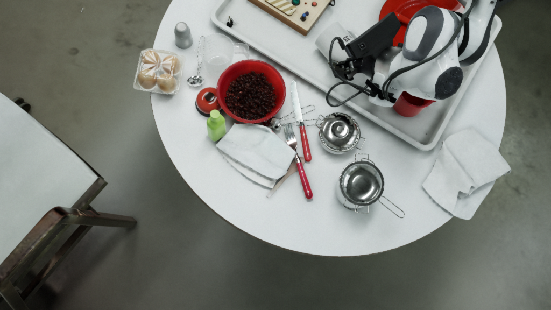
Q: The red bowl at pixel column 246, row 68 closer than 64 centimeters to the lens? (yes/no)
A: no
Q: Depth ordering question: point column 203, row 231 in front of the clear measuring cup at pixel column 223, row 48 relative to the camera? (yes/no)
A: no
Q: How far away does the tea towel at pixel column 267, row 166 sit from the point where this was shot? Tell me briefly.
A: Around 117 centimeters.
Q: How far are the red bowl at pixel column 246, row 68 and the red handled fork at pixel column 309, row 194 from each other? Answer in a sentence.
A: The distance is about 34 centimeters.
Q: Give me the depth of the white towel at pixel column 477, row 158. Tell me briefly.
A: 122 centimeters, roughly.
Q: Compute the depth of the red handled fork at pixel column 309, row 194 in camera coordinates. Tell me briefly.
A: Around 117 centimeters.
